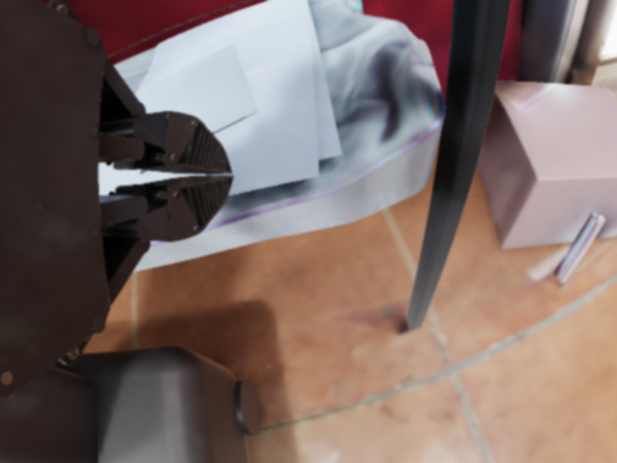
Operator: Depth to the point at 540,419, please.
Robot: About 0.437 metres.
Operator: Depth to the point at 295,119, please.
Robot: About 0.227 metres.
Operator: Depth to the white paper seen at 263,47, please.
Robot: About 0.304 metres.
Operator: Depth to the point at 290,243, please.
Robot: About 0.722 metres.
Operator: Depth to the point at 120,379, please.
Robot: About 0.375 metres.
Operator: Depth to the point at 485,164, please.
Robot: About 0.674 metres.
